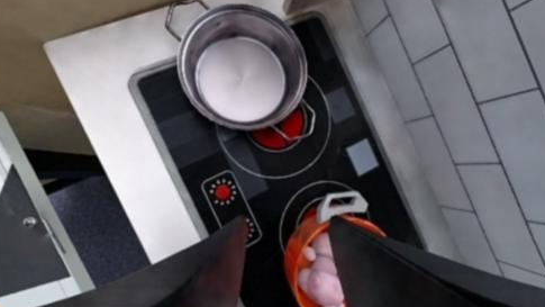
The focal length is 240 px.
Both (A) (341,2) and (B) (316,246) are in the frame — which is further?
(A) (341,2)

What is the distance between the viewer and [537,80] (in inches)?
5.40

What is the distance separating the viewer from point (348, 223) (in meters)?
0.085

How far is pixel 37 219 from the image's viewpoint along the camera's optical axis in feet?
0.688

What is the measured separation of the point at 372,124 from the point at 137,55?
0.218 metres

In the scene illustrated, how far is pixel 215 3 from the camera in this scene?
210 mm

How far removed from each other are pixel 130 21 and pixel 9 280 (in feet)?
0.809

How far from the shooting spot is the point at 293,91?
19.5 centimetres

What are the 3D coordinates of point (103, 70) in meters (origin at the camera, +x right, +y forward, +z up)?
(-0.135, 0.188, 0.067)

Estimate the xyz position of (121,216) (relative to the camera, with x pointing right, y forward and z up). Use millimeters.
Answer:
(-486, 754, -203)

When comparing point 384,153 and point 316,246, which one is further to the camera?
point 384,153

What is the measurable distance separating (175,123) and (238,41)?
0.294 ft

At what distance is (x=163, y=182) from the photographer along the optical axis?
0.630ft

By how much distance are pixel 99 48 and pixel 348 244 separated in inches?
9.00

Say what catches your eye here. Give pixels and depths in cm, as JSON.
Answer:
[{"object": "silver container", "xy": [242, 87], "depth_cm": 20.4}]

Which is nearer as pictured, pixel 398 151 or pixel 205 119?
pixel 205 119

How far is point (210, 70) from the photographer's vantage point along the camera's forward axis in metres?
0.200

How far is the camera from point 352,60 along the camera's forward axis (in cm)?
23.4
